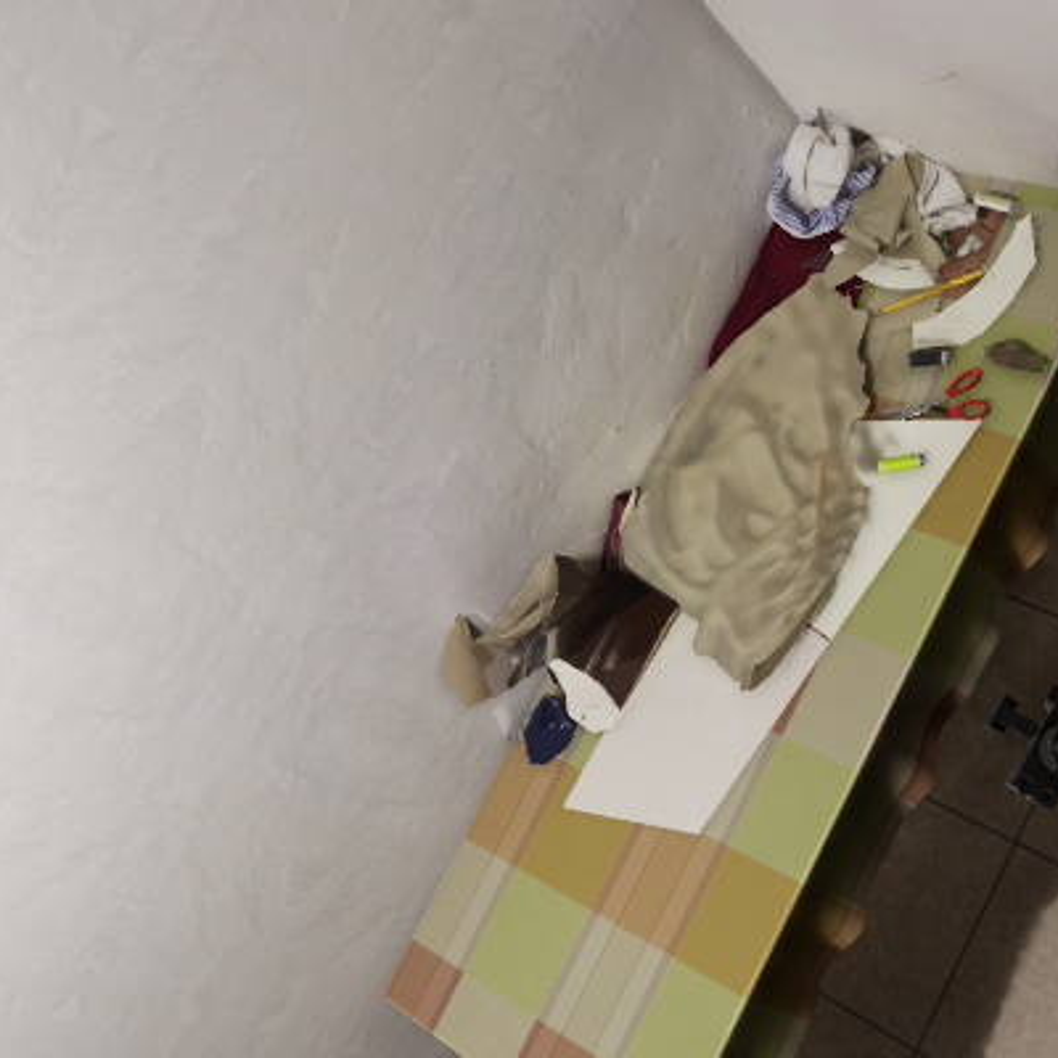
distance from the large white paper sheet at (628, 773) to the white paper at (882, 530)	0.53 metres
